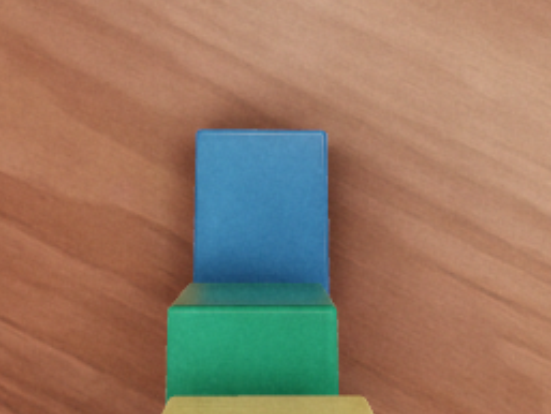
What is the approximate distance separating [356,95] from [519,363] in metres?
0.07

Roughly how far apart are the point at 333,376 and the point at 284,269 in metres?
0.03

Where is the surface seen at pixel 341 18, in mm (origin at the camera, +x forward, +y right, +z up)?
(155, 17, 49)

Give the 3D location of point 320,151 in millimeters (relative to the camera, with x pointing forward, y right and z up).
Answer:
(140, 10, 13)

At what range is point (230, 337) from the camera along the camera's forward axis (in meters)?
0.11

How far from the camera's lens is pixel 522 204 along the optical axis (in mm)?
156

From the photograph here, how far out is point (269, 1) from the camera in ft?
0.51

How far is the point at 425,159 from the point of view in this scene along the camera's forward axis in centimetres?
15.6

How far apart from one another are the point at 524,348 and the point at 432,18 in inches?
3.26

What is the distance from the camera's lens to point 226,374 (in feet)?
0.36

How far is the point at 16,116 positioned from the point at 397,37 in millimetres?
99

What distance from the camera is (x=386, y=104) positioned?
15.5 cm

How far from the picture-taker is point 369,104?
15.5cm

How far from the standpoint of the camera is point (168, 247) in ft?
0.51

